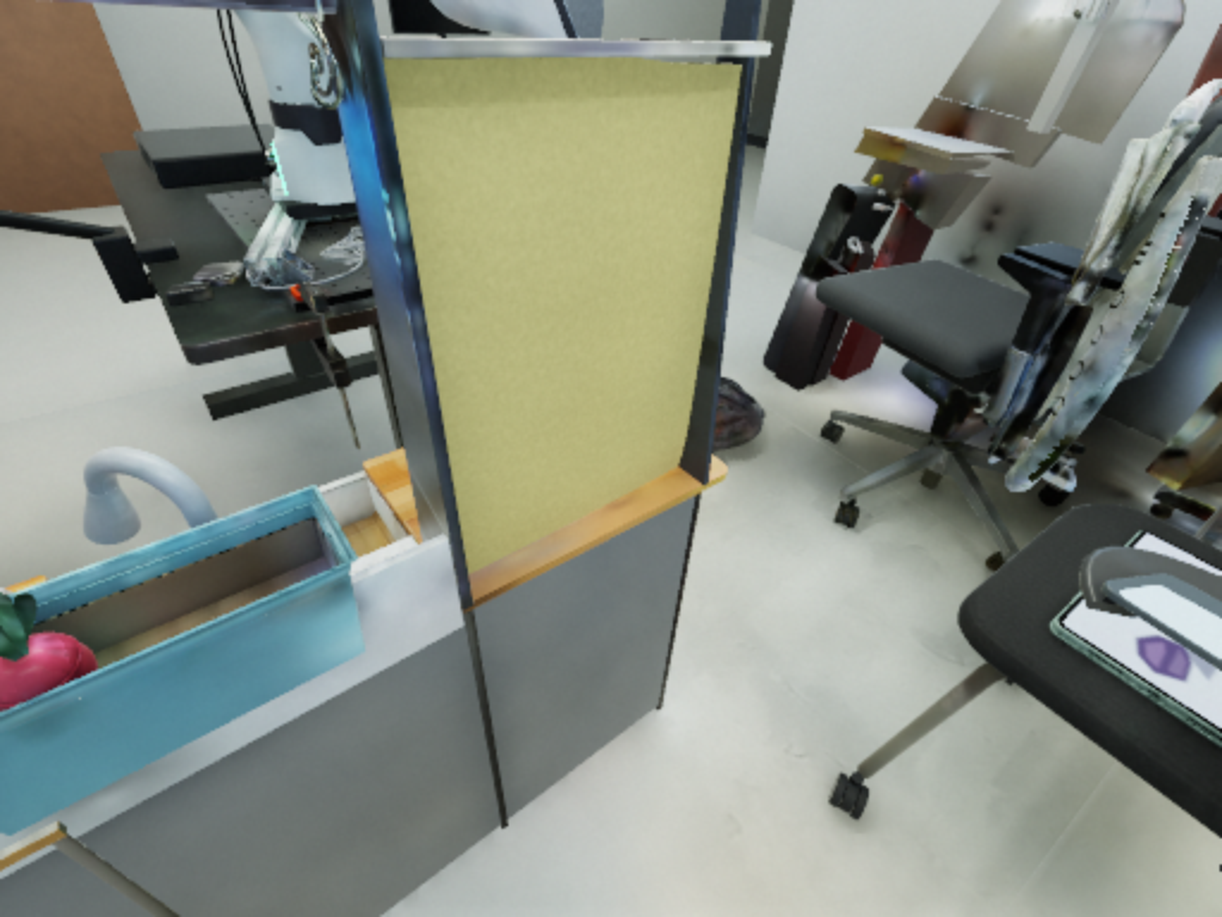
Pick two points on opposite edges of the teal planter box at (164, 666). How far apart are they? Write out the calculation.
Physical size ~ 14.5 cm
Edge pixels: (108, 559), (201, 737)
Size in the image = sqrt((201 - 108)**2 + (737 - 559)**2) = 201 px
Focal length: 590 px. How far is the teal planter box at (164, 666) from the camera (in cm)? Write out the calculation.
Distance from the camera = focal length * physical size / size in the image = 590 * 14.5 / 201 = 42.6 cm
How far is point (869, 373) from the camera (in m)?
2.210
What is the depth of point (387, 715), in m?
0.609
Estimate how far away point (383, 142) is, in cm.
33.7
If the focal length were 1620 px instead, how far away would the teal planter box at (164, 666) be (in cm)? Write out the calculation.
Distance from the camera = focal length * physical size / size in the image = 1620 * 14.5 / 201 = 116.9 cm
